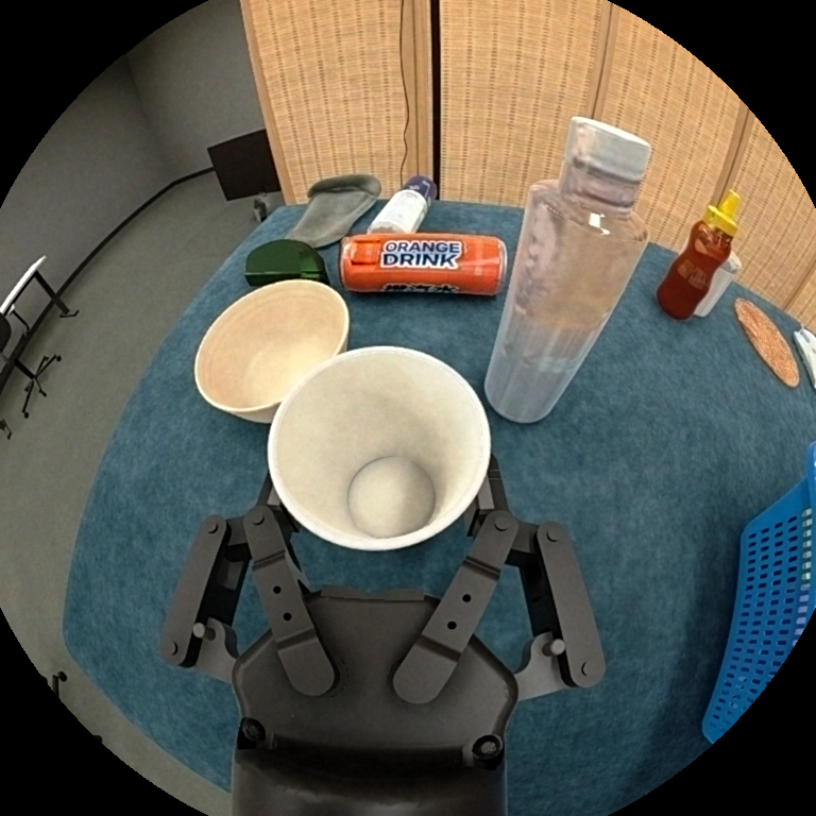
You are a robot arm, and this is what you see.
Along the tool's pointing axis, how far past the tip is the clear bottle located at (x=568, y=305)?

2.5 cm

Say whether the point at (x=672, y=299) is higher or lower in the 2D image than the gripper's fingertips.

higher

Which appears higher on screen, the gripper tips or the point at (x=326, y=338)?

the point at (x=326, y=338)

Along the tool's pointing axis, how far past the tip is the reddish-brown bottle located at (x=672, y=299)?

18.0 cm

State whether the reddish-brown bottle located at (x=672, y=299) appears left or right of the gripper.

right

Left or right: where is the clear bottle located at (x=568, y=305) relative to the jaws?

right

